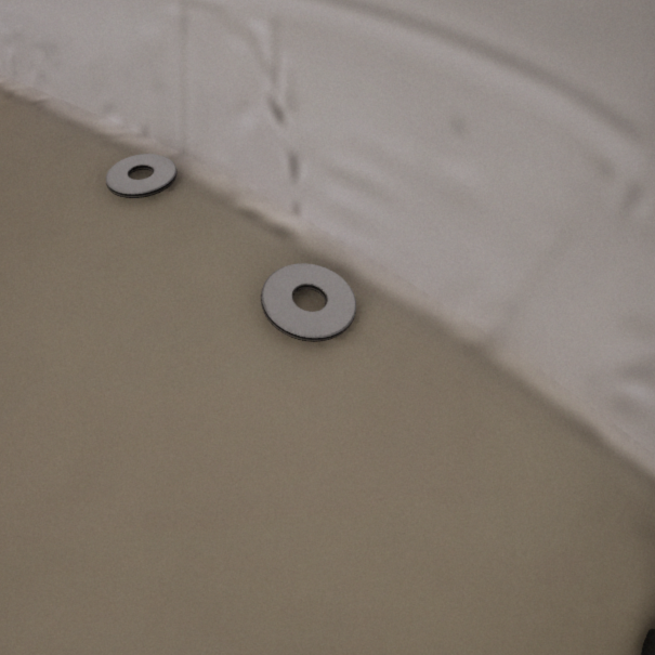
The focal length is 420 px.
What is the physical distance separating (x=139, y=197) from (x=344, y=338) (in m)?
0.065

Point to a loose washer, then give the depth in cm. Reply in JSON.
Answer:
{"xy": [280, 284], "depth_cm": 8.9}

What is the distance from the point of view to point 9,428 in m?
0.060

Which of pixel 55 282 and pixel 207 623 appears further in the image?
pixel 55 282

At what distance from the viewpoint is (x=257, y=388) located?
0.076 m

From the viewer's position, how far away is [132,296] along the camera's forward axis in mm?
82

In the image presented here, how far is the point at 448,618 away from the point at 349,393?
0.045 meters

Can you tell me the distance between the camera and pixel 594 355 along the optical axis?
3.20 inches

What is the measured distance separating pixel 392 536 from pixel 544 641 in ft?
0.124

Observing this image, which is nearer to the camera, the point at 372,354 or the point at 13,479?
the point at 13,479

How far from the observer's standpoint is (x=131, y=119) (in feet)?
0.382

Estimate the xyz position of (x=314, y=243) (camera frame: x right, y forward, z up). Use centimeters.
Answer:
(-0.3, 10.2, 2.1)

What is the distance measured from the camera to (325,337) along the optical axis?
0.083 meters

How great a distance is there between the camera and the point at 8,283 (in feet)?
0.252

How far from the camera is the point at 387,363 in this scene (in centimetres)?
8.5

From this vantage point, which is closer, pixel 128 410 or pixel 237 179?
pixel 128 410

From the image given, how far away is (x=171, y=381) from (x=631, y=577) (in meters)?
0.106

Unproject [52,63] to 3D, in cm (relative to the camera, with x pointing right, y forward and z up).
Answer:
(-10.5, 11.7, 10.3)
